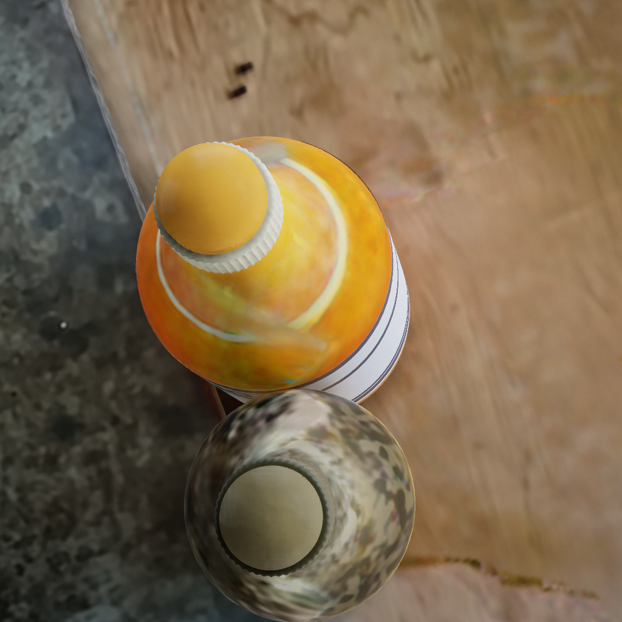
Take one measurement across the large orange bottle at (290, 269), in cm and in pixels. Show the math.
True size ~ 7.6 cm
Endpoints: (136, 268), (402, 271)
Size in the image = sqrt((402 - 136)**2 + (271 - 268)**2) = 266 px
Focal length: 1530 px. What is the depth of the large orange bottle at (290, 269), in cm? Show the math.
Distance from the camera = focal length * true size / size in the image = 1530 * 7.6 / 266 = 43.7 cm
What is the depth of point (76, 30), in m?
0.555
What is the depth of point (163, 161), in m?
0.549
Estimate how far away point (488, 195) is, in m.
0.533
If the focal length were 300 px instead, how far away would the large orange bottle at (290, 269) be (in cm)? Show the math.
Distance from the camera = focal length * true size / size in the image = 300 * 7.6 / 266 = 8.6 cm
